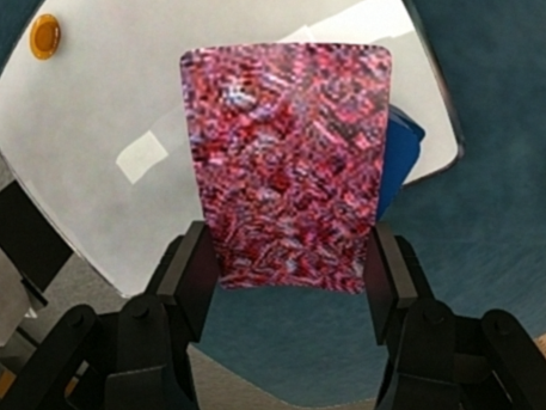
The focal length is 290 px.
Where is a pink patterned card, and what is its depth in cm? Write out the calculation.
Position in the image: (319, 172)
Opposite edges: (193, 162), (382, 169)
Apparent span = √((382 − 193)² + (169 − 162)²) = 189 px
Real span ≈ 5.6 cm
Distance from the camera = focal length × real span / apparent span = 290 × 5.6 / 189 = 8.6 cm
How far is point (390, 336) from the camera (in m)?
0.07
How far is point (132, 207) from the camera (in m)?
0.18
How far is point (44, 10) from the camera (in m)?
0.10
